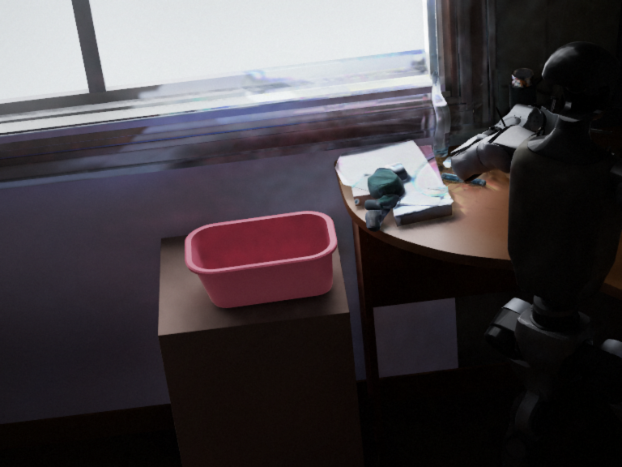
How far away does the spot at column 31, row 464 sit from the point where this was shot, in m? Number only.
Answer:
3.6
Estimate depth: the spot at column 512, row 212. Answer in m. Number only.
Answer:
2.6
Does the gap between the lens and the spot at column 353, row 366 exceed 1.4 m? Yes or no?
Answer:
yes
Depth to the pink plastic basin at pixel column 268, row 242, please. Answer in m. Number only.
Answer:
3.1
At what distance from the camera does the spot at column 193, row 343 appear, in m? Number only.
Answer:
3.0
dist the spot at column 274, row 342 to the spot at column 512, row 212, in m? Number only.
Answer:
0.7
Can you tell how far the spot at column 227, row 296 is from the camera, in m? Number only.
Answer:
3.0
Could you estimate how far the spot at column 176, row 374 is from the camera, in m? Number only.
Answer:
3.0
